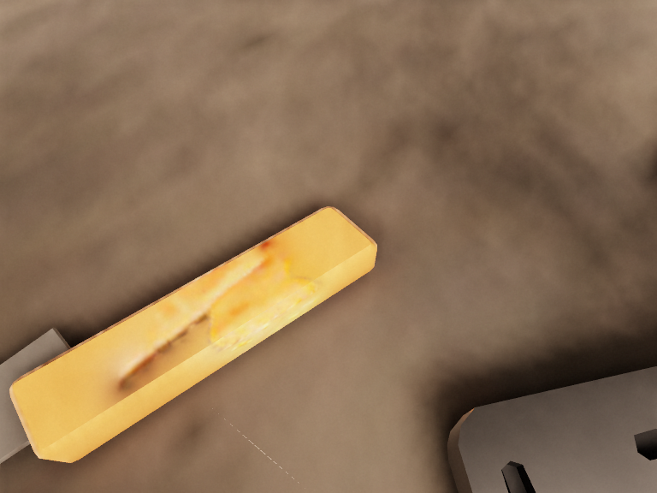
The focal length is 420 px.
> What depth would a depth sensor at the camera report for the point at <192, 195>?
A: 97 millimeters
B: 144 millimeters
C: 65 millimeters
D: 44 millimeters
B: 144 millimeters
> Estimate the real-world distance between the point at <186, 107> and the yellow handled knife at <145, 343>.
A: 206 millimeters
B: 421 millimeters
C: 49 millimeters
D: 101 millimeters
D: 101 millimeters
> Kindly provide the distance between the point at <623, 249> and the point at <651, 135>.
A: 106 millimeters
B: 199 millimeters
C: 56 millimeters
D: 30 millimeters
C: 56 millimeters
> In this image, which is closer: the point at <186, 107> or the yellow handled knife at <145, 343>?
A: the yellow handled knife at <145, 343>
B: the point at <186, 107>
A: the yellow handled knife at <145, 343>
> What depth would a depth sensor at the camera report for the point at <651, 135>?
A: 156 millimeters
B: 85 millimeters
A: 156 millimeters
